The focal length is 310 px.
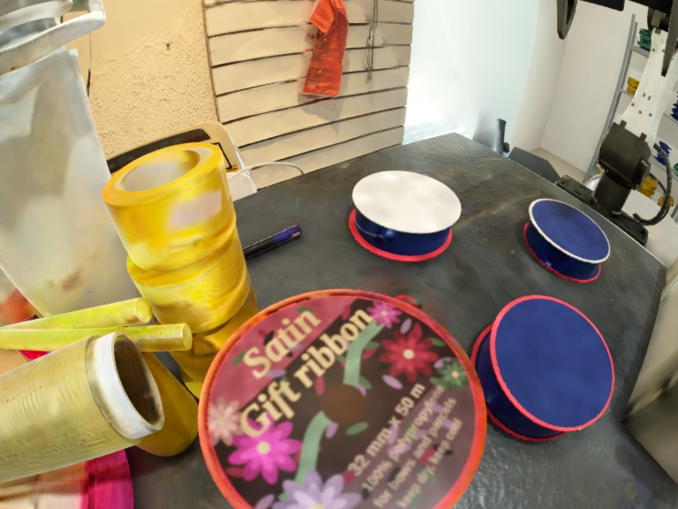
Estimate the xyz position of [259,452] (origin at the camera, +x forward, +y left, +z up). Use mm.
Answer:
(80, 24, -60)

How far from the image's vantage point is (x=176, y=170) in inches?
5.02

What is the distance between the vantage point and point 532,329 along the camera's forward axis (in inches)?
6.55

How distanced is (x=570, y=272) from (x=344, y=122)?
1131mm

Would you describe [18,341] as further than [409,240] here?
No

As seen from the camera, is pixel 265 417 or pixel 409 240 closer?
pixel 265 417

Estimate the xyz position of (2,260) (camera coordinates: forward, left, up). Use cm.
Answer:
(8.4, 15.6, -0.3)

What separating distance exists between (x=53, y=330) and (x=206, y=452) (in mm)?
98

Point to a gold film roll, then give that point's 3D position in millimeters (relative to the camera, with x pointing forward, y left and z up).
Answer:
(42,428), at (52, 87, -51)

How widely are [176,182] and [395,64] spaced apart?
4.467ft

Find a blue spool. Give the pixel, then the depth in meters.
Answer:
[573, 255], 0.217 meters

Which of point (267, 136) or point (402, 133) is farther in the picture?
point (402, 133)

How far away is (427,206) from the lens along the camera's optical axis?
0.847 feet

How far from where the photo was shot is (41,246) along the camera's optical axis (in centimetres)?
9.3

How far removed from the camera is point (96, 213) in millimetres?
118

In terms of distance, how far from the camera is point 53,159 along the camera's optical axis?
8.6 cm

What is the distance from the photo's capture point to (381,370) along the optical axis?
0.335 feet

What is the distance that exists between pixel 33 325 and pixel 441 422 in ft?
0.685

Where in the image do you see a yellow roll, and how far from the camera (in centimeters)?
(177, 187), 9.5 centimeters

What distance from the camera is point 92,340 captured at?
7.6 cm
